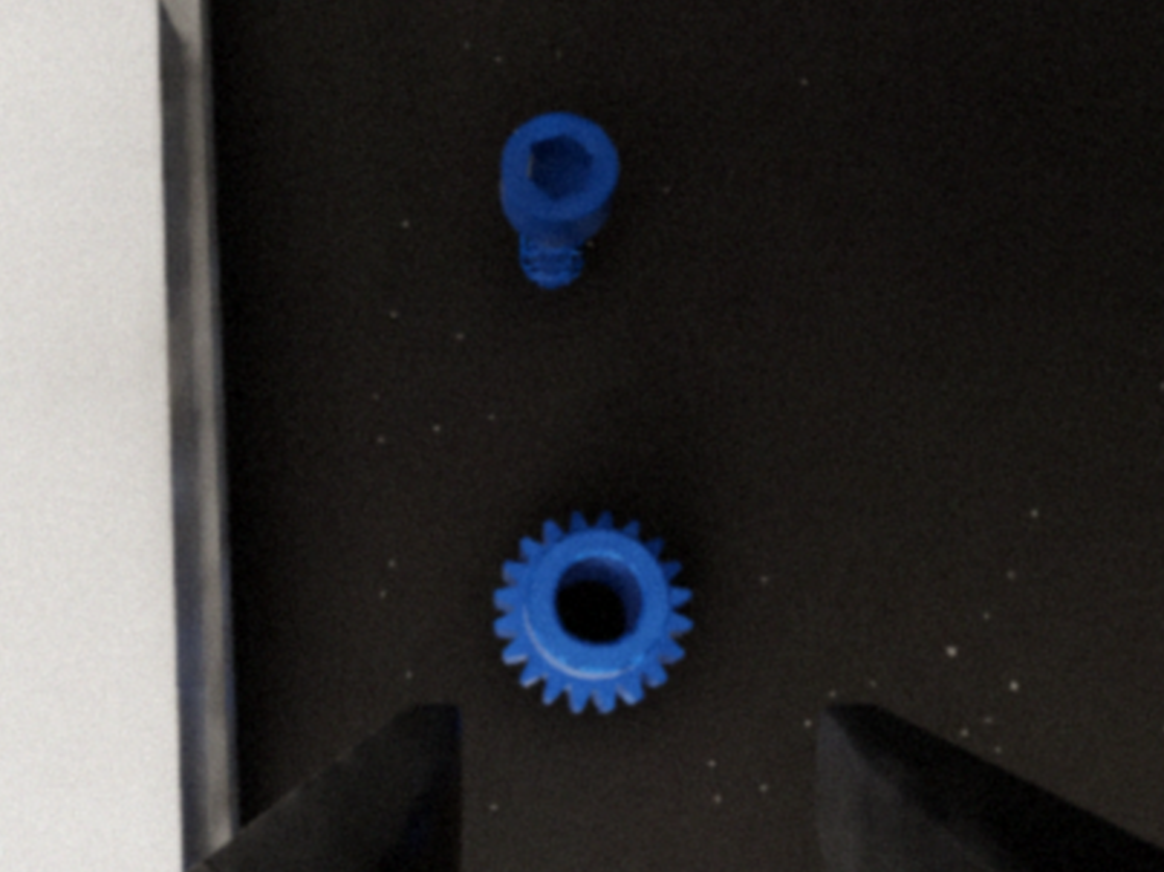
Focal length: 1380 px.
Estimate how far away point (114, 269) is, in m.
0.155
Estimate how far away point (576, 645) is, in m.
0.144
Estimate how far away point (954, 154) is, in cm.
17.9
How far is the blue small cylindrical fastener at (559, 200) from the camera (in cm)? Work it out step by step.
True size ≈ 1.2 cm
Endpoints: (503, 200), (614, 200)
Size in the image = 614 − 503 = 111 px
Depth = focal length × true size / size in the image = 1380 × 1.2 / 111 = 14.9 cm
